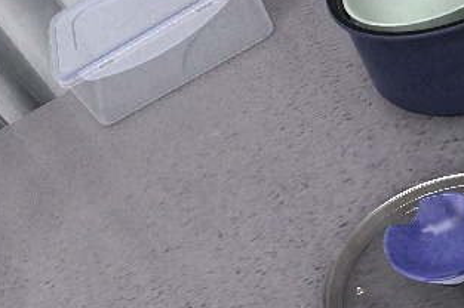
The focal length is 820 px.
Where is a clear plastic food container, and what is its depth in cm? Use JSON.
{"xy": [151, 82], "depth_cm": 77.0}
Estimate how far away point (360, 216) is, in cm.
55.5
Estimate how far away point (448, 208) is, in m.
0.46
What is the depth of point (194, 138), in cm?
71.2
